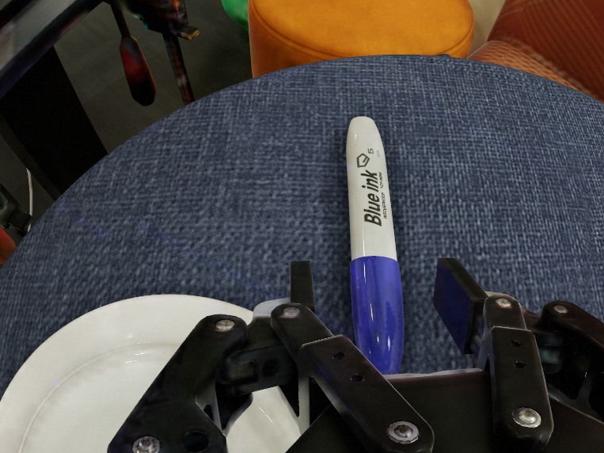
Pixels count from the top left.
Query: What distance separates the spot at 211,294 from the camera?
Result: Roughly 20.3 centimeters.
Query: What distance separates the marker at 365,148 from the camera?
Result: Roughly 22.1 centimeters.
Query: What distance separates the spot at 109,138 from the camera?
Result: Roughly 114.6 centimeters.
